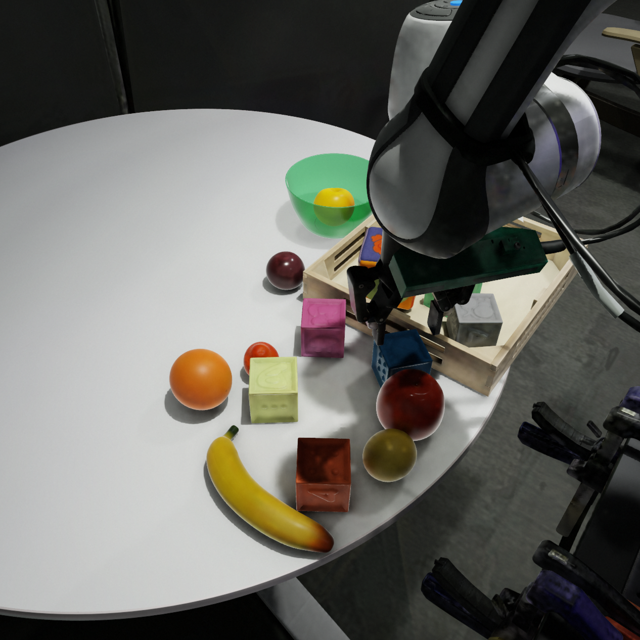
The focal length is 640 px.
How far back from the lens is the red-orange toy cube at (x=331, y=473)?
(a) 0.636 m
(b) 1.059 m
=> (a)
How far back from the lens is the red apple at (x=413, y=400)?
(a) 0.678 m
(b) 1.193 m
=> (a)
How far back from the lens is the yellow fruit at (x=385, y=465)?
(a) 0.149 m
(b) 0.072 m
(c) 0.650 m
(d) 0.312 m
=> (c)
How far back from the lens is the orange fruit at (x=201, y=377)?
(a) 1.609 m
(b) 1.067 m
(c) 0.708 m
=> (c)
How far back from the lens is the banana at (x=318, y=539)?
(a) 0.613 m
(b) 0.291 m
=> (a)
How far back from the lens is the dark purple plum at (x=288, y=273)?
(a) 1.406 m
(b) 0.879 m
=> (b)
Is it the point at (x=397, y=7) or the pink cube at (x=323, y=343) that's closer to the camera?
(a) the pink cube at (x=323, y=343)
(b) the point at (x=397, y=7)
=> (a)
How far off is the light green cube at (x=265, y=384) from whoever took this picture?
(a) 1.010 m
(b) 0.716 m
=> (b)
